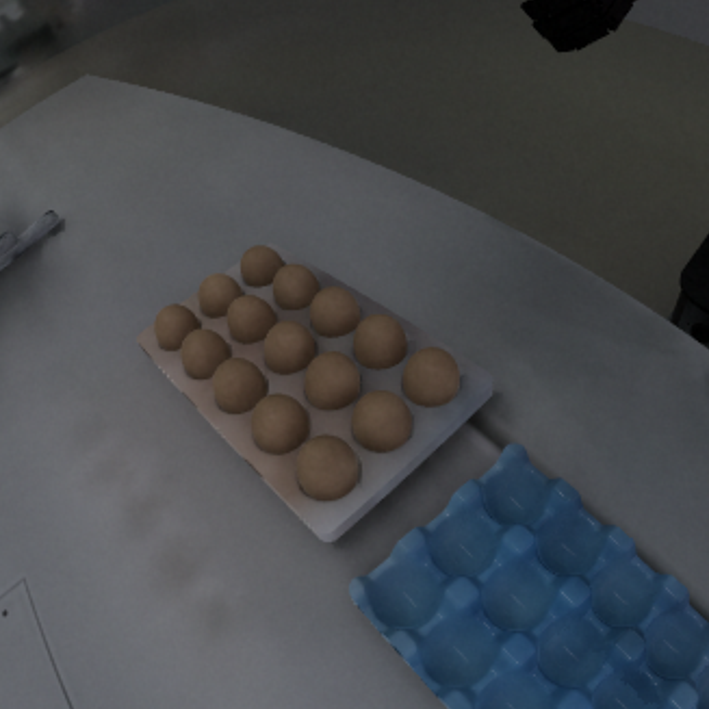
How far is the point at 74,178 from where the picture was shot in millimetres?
882

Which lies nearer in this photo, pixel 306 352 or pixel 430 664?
pixel 430 664

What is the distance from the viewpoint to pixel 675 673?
0.235 m

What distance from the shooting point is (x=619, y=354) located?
41.4 cm

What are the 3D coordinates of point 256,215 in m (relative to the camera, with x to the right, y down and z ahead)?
(-0.117, -0.173, 0.636)

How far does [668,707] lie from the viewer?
209 millimetres

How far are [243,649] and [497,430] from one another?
23.7cm

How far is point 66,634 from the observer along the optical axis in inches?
12.41

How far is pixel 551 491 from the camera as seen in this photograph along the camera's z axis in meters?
0.310

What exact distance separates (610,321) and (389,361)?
0.209 metres

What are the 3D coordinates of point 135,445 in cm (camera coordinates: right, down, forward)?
(-18.9, 7.6, 42.6)

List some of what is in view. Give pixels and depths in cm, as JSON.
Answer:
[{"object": "brown egg", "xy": [337, 306], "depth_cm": 42.2}, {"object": "blue egg tray", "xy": [501, 647], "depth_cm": 25.0}]

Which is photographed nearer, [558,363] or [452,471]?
[452,471]

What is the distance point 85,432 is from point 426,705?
0.374 m

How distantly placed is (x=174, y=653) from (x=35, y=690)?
0.125m

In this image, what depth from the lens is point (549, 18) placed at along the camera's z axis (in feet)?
1.989

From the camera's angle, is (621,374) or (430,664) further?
(621,374)

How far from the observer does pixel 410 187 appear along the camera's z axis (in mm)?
624
